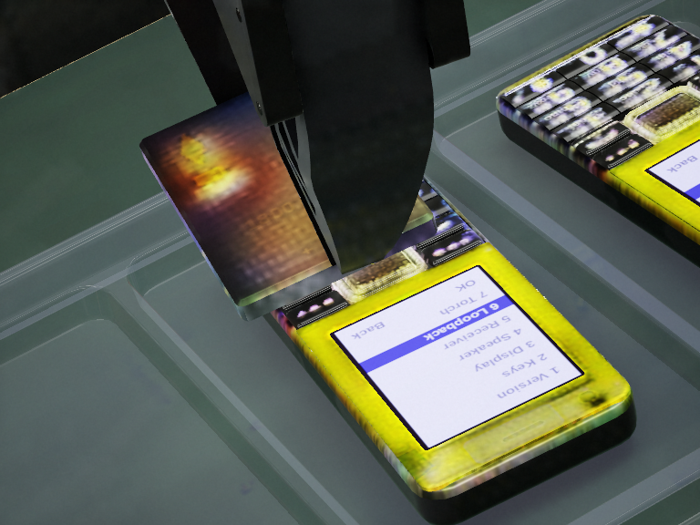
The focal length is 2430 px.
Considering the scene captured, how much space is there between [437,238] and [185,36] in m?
0.101

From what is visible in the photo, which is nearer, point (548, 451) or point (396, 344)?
point (548, 451)

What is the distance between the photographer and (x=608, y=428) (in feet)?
1.758

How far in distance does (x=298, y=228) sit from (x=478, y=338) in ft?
0.273

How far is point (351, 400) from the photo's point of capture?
555 millimetres

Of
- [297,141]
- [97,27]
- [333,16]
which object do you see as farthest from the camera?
[97,27]

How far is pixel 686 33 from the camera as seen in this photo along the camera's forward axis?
64.8cm

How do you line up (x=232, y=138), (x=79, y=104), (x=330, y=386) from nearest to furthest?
(x=232, y=138), (x=330, y=386), (x=79, y=104)

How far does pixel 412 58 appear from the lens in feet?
1.417

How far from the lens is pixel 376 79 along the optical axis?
0.432m

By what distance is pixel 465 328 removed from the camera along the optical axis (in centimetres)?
56.7

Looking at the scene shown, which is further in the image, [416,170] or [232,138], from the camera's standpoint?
[232,138]

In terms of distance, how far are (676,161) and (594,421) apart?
95 millimetres

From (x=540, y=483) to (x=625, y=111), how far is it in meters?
0.128

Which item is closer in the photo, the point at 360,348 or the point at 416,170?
the point at 416,170

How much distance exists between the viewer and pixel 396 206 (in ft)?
1.514

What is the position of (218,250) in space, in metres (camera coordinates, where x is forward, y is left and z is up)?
(0.495, 0.027, 0.003)

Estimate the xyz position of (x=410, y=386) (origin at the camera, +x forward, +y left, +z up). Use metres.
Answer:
(0.554, -0.014, -0.028)

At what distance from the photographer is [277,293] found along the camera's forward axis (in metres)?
0.482

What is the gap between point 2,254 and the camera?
2.173 ft

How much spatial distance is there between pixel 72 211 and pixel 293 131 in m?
0.234

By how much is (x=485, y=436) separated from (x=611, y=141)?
0.367ft

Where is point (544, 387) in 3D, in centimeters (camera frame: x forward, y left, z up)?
(54.3, -4.4, -2.8)
